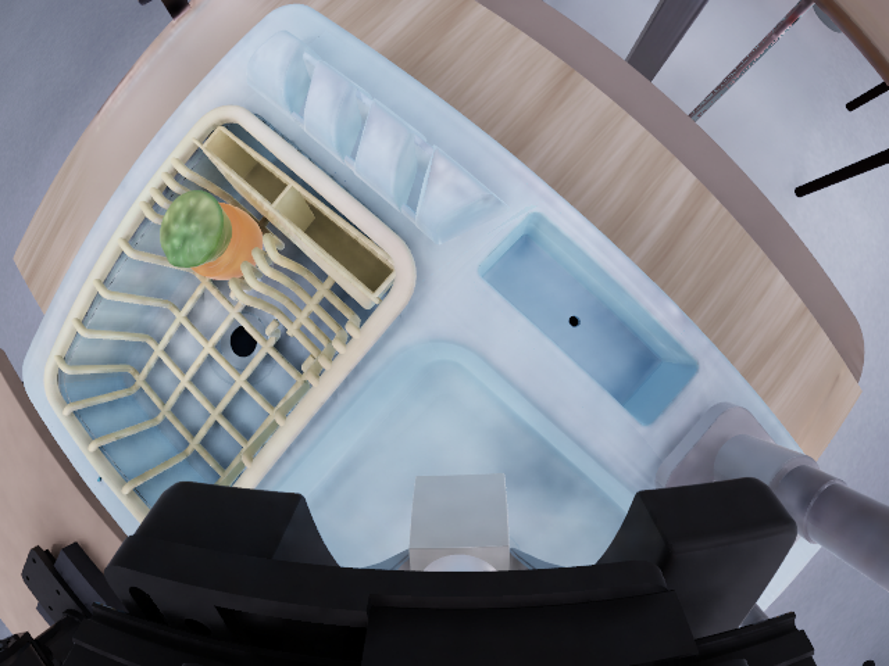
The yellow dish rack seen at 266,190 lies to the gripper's left.
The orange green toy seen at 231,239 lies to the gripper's left.
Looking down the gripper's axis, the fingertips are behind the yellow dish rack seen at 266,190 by 11.5 cm.
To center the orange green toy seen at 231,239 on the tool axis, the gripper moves 10.0 cm to the left and 9.7 cm up.
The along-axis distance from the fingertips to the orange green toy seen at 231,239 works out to 7.7 cm.
